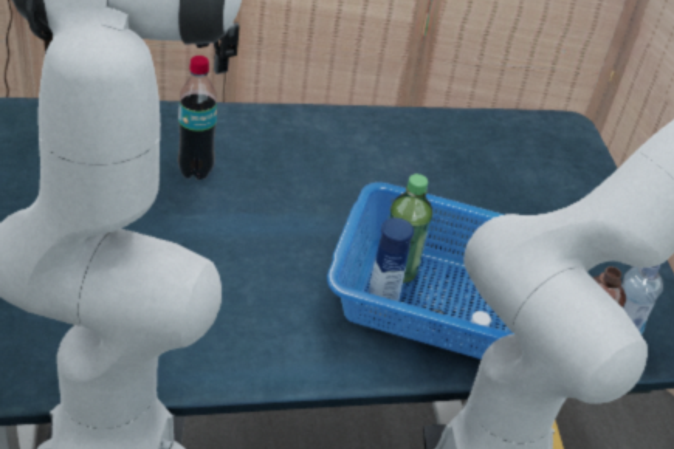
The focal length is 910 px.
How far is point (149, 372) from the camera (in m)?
1.034
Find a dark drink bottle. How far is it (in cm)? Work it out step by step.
Position in the image: (205, 107)
Endpoints: (179, 125), (215, 125)
Apparent span = 215 - 179 = 36 px
Physical span ≈ 5.9 cm
Distance = focal length · physical span / apparent span = 910 · 5.9 / 36 = 149.1 cm
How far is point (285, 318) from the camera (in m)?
1.405
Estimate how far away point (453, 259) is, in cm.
155.1
